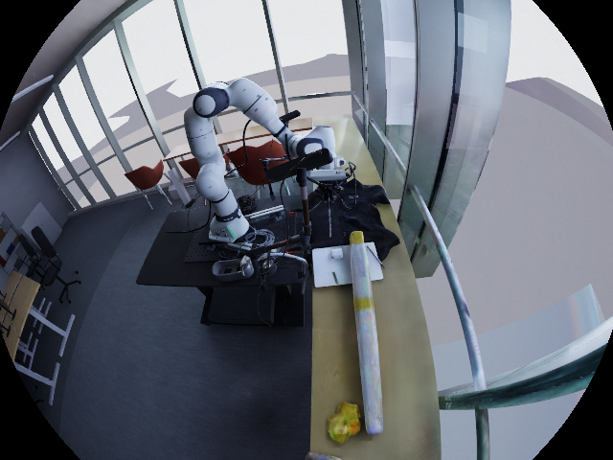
- camera range to the long wrapped package at pixel (358, 251): 932 mm
- estimated 3D distance, the long wrapped package at pixel (358, 251) to the spot at (154, 256): 1170 mm
- distance from the white board at pixel (323, 263) to the spot at (213, 105): 769 mm
- larger camera distance the white board at pixel (323, 263) or the spot at (192, 398): The spot at (192, 398)
- range to the spot at (213, 105): 571 mm
